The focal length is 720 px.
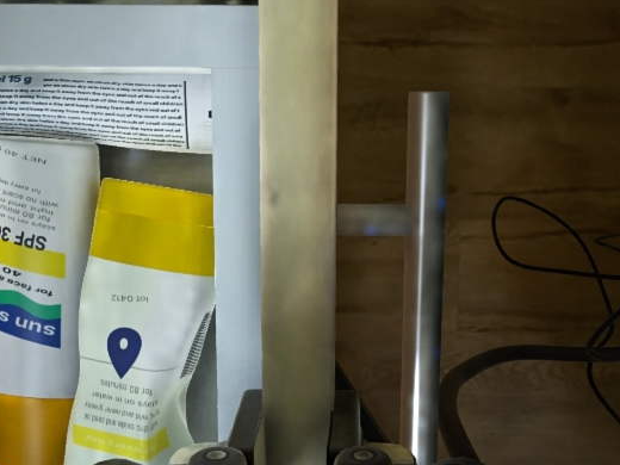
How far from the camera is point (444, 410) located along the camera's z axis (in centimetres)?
40.6

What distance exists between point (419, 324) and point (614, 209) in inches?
32.64

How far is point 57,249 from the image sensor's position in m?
0.239

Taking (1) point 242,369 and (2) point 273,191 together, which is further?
(1) point 242,369

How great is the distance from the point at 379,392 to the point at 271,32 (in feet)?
2.932

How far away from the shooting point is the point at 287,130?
16.6 cm

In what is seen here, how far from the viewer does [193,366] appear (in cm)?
25.3

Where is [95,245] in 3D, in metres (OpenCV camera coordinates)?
(-0.068, 0.004, 0.234)

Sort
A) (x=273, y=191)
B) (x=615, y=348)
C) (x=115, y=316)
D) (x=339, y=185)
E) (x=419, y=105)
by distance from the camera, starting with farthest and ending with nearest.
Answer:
(x=339, y=185) > (x=615, y=348) > (x=115, y=316) > (x=419, y=105) > (x=273, y=191)

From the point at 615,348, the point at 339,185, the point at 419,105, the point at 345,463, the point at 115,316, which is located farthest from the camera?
the point at 339,185

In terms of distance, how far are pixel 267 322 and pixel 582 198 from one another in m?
0.863

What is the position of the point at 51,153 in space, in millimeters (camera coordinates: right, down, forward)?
(-82, -25, 234)

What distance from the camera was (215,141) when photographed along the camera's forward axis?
197mm

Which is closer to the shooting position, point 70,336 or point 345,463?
point 345,463

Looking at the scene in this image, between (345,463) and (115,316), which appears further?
(115,316)

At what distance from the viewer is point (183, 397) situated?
0.259 m

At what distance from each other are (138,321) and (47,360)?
0.138 ft

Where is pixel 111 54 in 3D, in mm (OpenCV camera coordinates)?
(-53, -47, 194)

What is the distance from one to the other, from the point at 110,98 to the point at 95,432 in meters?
0.106

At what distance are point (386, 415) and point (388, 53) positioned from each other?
0.495 meters

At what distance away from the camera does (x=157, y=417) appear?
0.230 meters

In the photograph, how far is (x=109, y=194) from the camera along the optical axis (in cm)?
23.2

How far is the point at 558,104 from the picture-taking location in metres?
0.930
